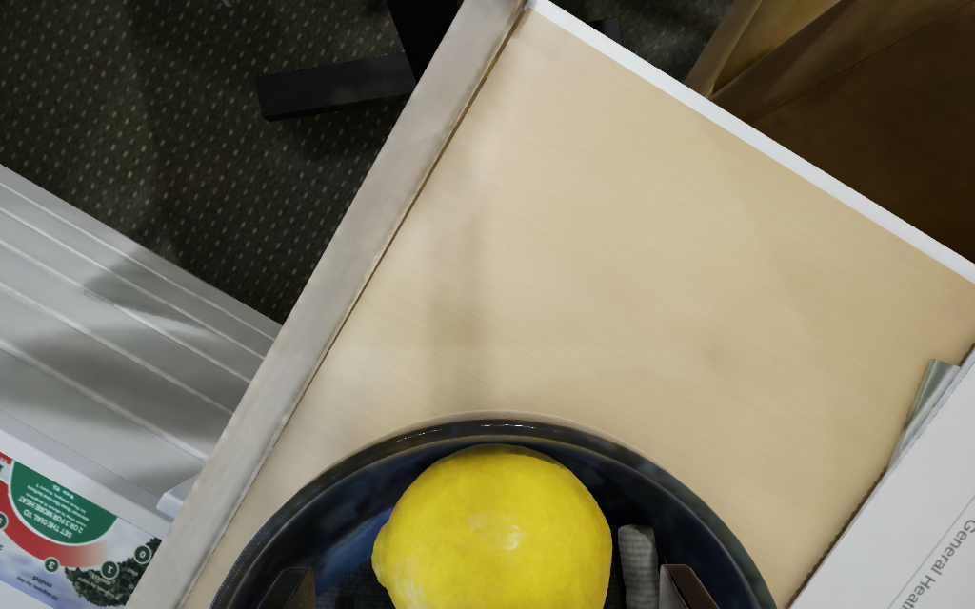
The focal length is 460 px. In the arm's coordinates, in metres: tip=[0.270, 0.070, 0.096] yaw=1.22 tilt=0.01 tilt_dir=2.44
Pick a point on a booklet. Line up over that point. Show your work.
Booklet: pixel (932, 391)
Where the gripper would land: (485, 480)
Error right in the image ≈ 0.188 m
Error up in the image ≈ 0.033 m
Image right, in the arm's axes = (cos(yaw), sin(yaw)) = (cos(1.22), sin(1.22)) = (0.344, 0.939)
Image up, in the arm's axes = (-sin(yaw), cos(yaw)) = (-0.939, 0.344)
Move = error right · image right + error up · image up = 0.188 · (0.344, 0.939) + 0.033 · (-0.939, 0.344) = (0.034, 0.188) m
Target = tip + move = (0.270, 0.070) + (0.034, 0.188) = (0.304, 0.258) m
Length of the move = √(0.034² + 0.188²) = 0.191 m
Already lined up (within 0.02 m)? 0.191 ≥ 0.02, so no
